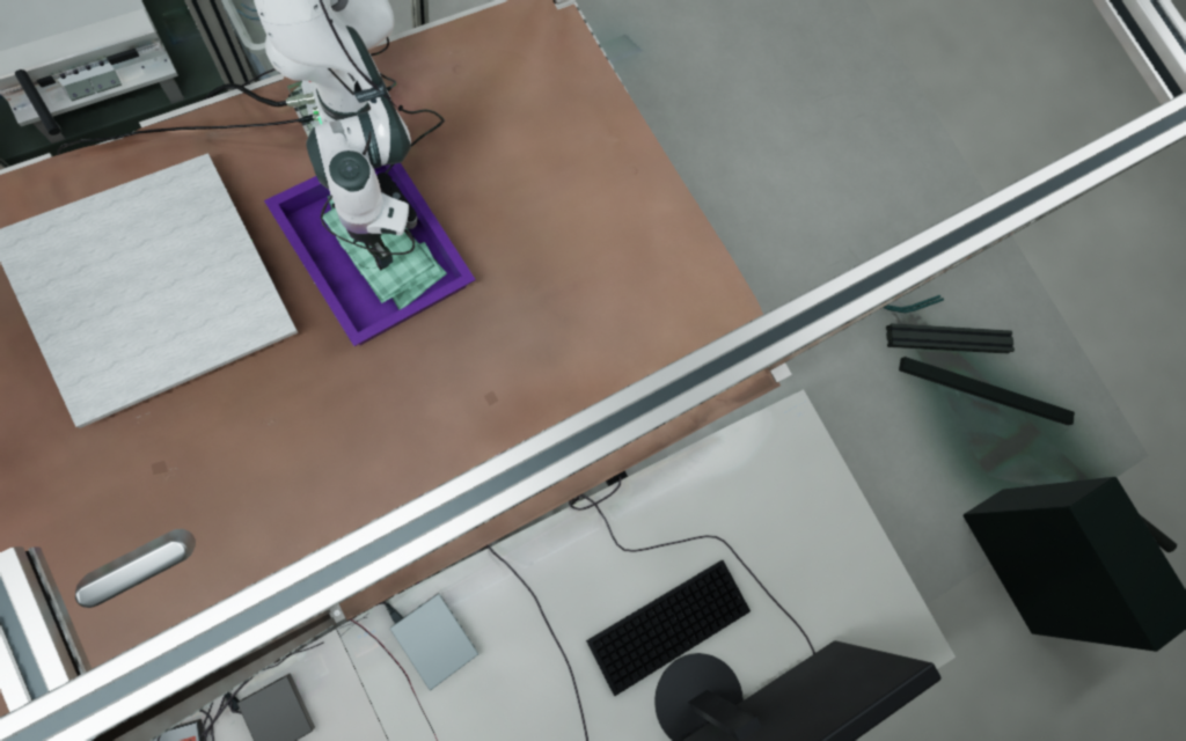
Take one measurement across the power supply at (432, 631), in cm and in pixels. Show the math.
Physical size ≈ 11.9 cm
Edge pixels: (403, 650), (455, 617)
Size in the image = √((455 − 403)² + (650 − 617)²) = 62 px
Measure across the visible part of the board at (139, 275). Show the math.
Physical size ≈ 44.7 cm
Edge pixels: (102, 192), (186, 381)
Size in the image = √((186 − 102)² + (381 − 192)²) = 207 px
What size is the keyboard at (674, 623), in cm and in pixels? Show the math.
Physical size ≈ 35.9 cm
Edge pixels: (600, 668), (737, 586)
Size in the image = √((737 − 600)² + (668 − 586)²) = 160 px
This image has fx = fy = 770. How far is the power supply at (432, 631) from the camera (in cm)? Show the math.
Distance = focal length × physical size / size in the image = 770 × 11.9 / 62 = 147.8 cm
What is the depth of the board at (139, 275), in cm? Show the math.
Distance = focal length × physical size / size in the image = 770 × 44.7 / 207 = 166.3 cm
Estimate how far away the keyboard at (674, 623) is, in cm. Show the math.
Distance = focal length × physical size / size in the image = 770 × 35.9 / 160 = 172.8 cm
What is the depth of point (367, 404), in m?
1.702
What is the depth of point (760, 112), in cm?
294.0
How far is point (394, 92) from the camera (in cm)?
188.2
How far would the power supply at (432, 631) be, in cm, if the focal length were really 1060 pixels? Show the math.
Distance = focal length × physical size / size in the image = 1060 × 11.9 / 62 = 203.5 cm
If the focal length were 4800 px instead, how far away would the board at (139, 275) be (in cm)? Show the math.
Distance = focal length × physical size / size in the image = 4800 × 44.7 / 207 = 1036.5 cm
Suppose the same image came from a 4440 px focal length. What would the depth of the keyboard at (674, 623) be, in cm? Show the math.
Distance = focal length × physical size / size in the image = 4440 × 35.9 / 160 = 996.2 cm
